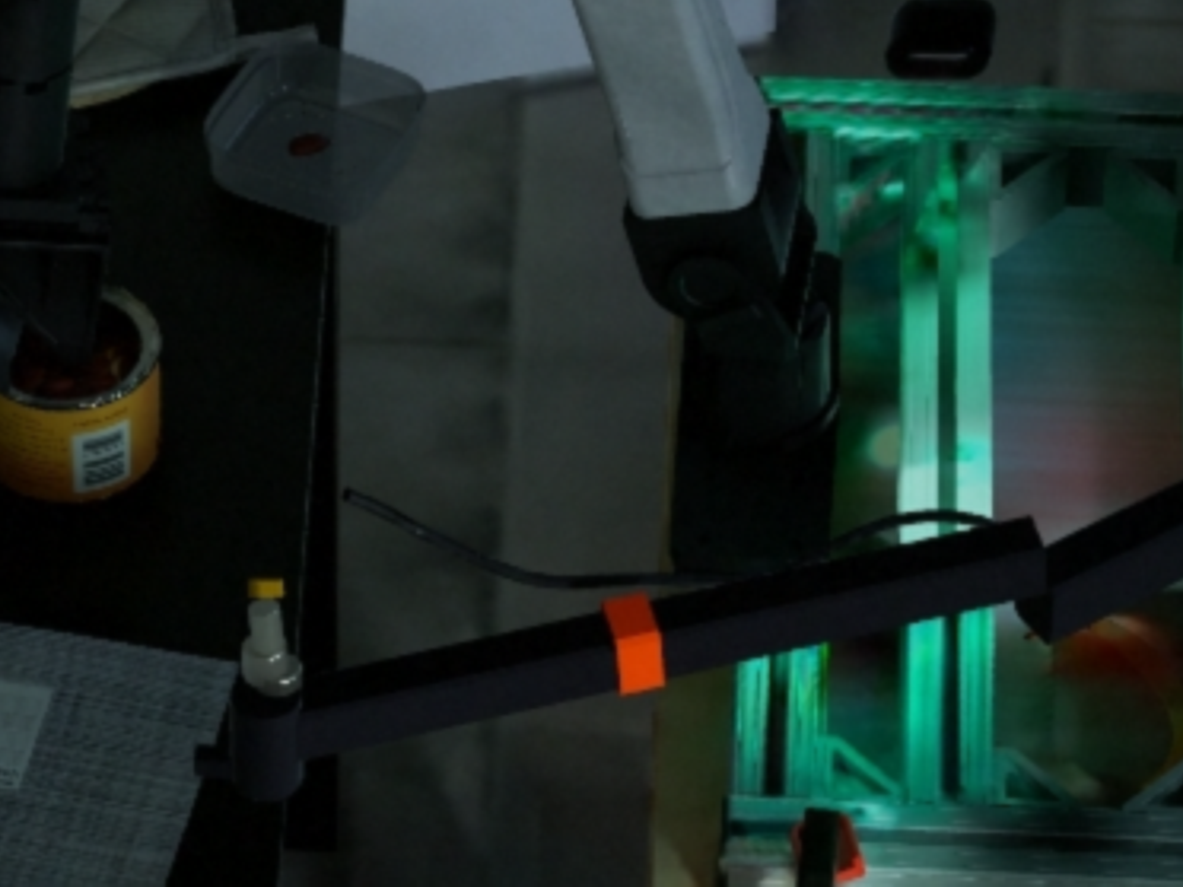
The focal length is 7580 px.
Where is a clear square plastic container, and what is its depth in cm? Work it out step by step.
Location: (332, 182)
Opposite edges: (216, 98), (406, 161)
Apparent size = sqrt((406 - 216)**2 + (161 - 98)**2) = 200 px
Actual size ~ 9.4 cm
Distance from the camera = focal length * actual size / apparent size = 7580 * 9.4 / 200 = 356.3 cm
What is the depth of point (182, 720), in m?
3.316
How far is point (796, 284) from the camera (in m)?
3.345
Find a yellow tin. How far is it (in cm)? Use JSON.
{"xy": [7, 440], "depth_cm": 340.2}
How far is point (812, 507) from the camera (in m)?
3.339
